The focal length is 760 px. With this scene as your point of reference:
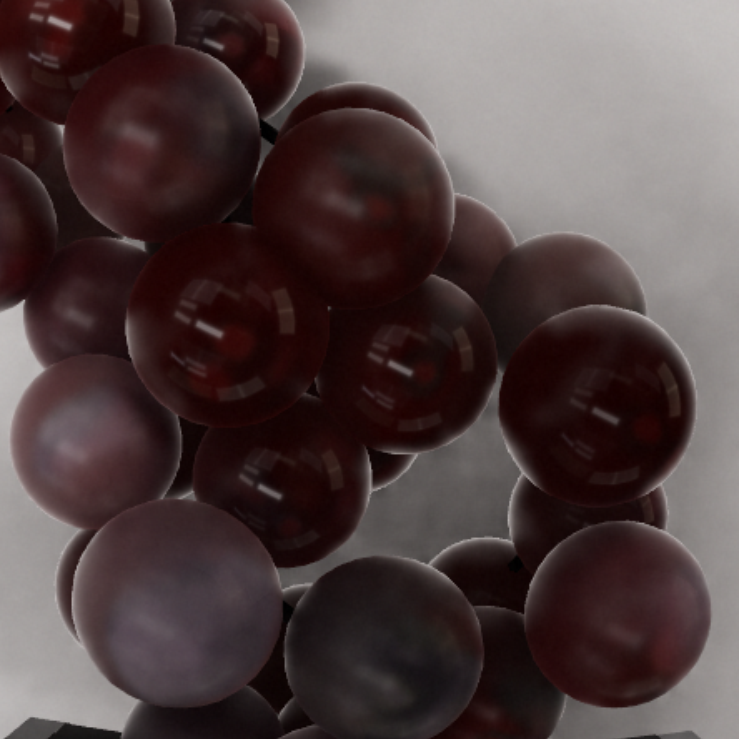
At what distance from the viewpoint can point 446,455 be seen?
123mm

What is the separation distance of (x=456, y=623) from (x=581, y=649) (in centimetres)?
1.2

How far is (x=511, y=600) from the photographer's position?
8.9 centimetres

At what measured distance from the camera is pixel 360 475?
7.7 centimetres

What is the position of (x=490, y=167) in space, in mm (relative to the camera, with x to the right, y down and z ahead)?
(20, -33, 120)

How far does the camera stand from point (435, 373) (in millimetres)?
71

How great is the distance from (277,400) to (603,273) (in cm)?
3.6

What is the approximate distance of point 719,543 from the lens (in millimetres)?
125

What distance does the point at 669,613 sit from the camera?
0.063m

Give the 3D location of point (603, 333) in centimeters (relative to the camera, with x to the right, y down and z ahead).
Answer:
(2.1, -0.3, 6.4)

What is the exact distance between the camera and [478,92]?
0.391 ft

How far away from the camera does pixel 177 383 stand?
64 millimetres

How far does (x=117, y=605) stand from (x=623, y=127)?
108mm

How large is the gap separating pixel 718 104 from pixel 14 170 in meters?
0.114

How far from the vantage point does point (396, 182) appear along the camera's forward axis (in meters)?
0.063

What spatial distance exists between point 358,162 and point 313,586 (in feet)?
0.129

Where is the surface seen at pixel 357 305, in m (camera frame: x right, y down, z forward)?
(-0.001, -0.006, 0.070)
